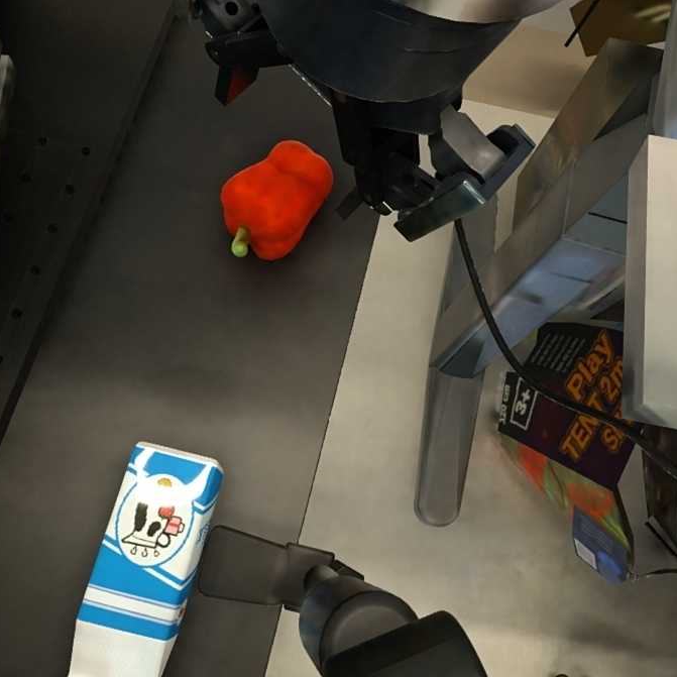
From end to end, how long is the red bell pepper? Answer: Around 7.3 cm
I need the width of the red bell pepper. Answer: Around 4.8 cm
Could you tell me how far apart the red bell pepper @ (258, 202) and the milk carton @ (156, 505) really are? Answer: Around 15.7 cm
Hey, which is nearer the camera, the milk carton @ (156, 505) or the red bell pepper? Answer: The milk carton
